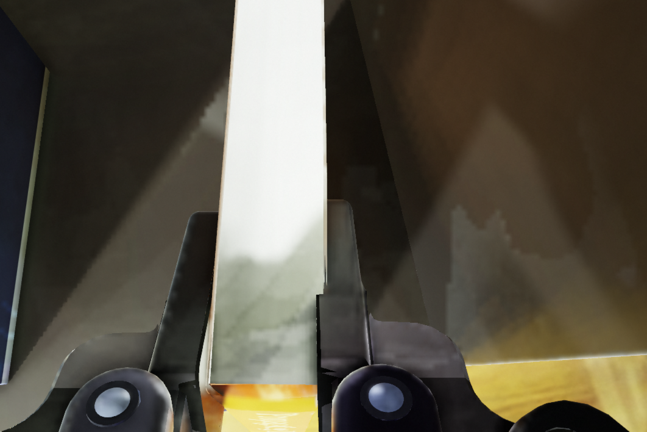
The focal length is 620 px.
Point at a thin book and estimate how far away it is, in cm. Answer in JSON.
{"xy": [258, 360], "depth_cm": 8.3}
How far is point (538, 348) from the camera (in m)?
0.199
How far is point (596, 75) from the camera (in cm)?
14.3
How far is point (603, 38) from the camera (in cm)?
13.9
